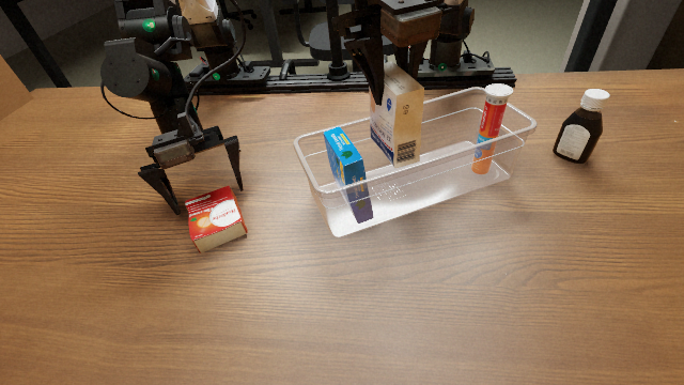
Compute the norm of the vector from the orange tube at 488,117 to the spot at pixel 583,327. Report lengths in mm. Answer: 272 millimetres
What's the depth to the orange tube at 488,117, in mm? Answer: 470 millimetres
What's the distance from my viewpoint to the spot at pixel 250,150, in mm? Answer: 649 millimetres
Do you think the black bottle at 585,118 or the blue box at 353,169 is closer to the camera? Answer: The blue box
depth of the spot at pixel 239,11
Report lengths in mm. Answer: 504 millimetres
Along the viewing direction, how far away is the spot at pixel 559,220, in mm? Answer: 464 millimetres
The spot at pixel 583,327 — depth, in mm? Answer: 359 millimetres
